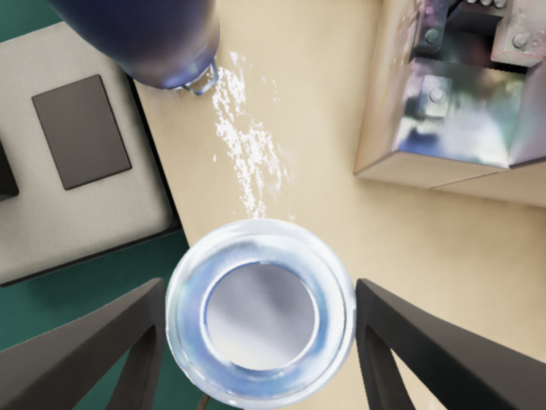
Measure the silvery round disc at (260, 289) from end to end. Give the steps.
Actual span ≈ 5.9 cm
Edge pixels: (260, 218), (260, 409)
Apparent span = 409 − 218 = 191 px
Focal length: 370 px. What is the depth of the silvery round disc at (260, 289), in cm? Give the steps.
Depth = focal length × actual span ÷ apparent span = 370 × 5.9 ÷ 191 = 11.4 cm
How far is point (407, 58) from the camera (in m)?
0.165
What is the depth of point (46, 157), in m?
0.770
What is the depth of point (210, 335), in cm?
11.2
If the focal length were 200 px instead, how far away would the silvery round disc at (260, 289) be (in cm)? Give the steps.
Depth = focal length × actual span ÷ apparent span = 200 × 5.9 ÷ 191 = 6.2 cm
